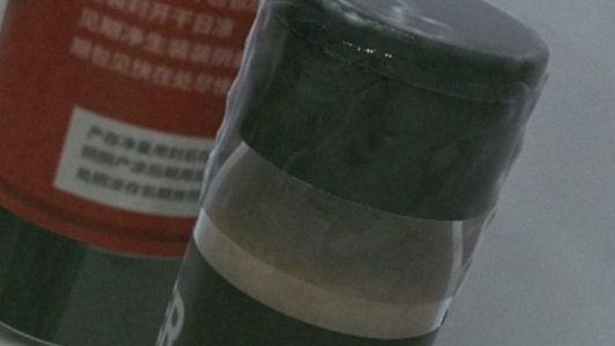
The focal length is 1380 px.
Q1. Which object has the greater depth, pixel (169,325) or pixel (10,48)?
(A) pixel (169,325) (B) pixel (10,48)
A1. B

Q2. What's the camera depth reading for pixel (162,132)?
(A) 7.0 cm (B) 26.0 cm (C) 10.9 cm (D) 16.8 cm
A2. B

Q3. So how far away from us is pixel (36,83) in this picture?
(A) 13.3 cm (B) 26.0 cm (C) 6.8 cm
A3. B

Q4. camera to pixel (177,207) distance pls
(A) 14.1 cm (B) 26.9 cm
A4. B

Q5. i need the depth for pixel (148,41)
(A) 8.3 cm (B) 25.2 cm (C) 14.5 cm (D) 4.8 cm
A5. B

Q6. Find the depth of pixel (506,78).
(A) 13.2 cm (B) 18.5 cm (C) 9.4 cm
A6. B

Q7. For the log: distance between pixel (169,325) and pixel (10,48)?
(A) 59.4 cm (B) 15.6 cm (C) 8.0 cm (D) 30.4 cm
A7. C

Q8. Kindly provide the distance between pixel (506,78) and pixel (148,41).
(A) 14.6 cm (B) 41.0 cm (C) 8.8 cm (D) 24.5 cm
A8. C

